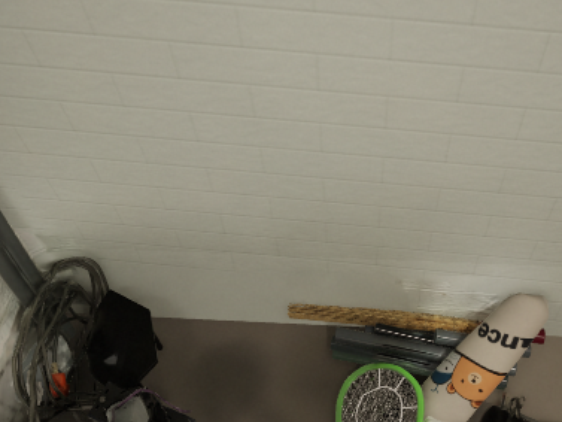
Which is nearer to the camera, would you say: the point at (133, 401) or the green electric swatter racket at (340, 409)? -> That would be the point at (133, 401).
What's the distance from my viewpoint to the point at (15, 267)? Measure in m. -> About 1.45 m.
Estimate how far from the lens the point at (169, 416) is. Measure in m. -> I'd say 1.34 m.
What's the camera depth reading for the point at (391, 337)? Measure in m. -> The depth is 1.58 m.
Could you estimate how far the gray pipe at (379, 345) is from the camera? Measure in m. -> 1.57 m.
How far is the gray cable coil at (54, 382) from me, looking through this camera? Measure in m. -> The camera is 1.47 m from the gray cable coil at (54, 382).
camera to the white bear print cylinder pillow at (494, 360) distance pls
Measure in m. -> About 1.44 m.
